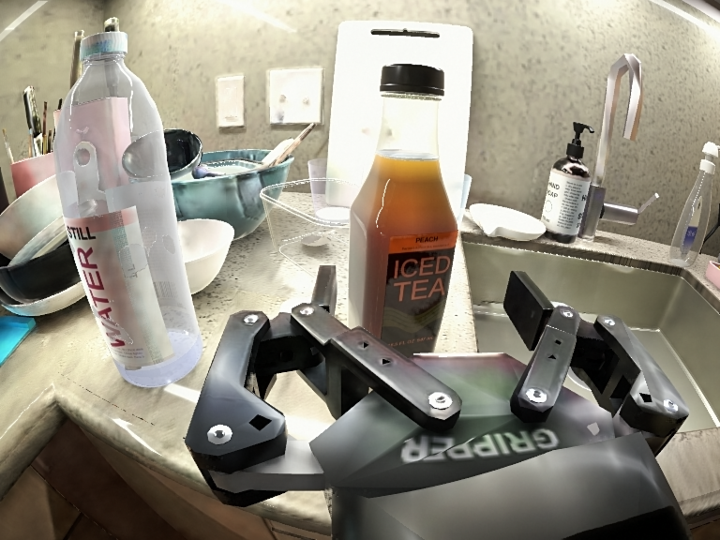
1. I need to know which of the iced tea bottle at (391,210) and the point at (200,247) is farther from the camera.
point at (200,247)
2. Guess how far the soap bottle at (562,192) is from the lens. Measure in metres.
0.49
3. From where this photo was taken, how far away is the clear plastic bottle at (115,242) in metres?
0.17
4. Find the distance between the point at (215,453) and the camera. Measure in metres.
0.06
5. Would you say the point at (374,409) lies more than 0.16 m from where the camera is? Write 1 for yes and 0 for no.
0
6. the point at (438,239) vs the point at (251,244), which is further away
point at (251,244)
